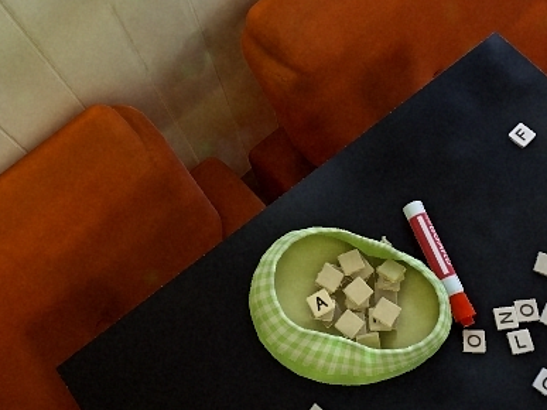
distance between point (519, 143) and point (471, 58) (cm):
10.6
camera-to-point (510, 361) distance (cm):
51.3
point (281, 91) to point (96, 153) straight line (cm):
23.3
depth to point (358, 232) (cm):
57.2
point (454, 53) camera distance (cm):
84.2
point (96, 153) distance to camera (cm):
68.2
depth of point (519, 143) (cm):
58.1
